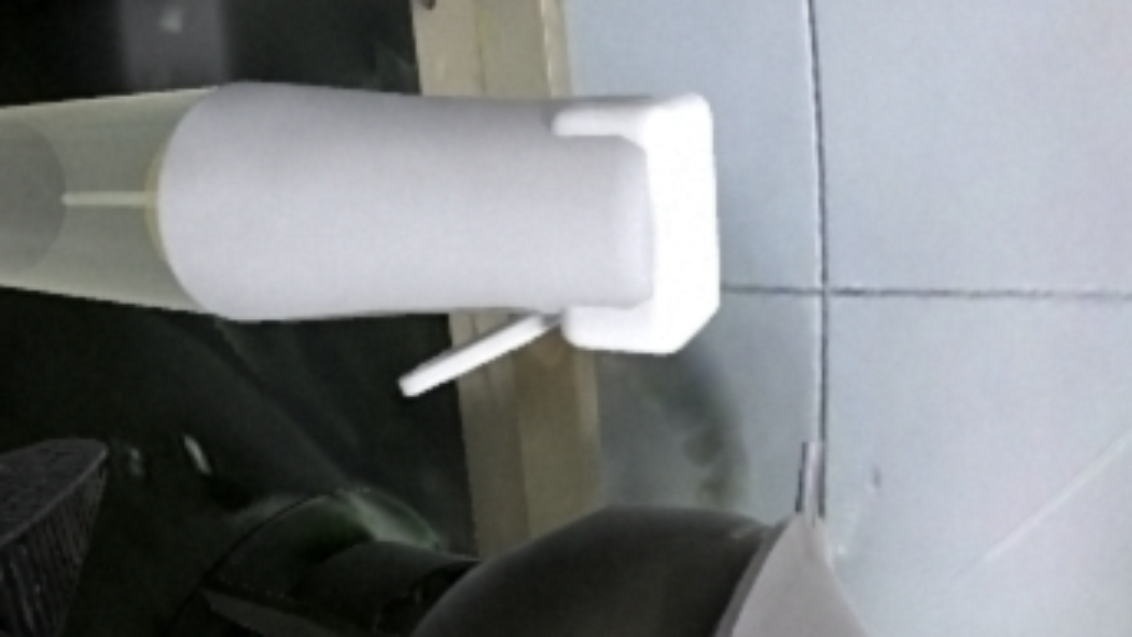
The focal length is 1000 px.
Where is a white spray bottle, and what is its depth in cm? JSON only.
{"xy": [61, 222], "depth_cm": 20.6}
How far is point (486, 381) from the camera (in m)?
0.50
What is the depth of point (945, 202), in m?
0.41
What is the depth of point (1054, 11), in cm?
36.5
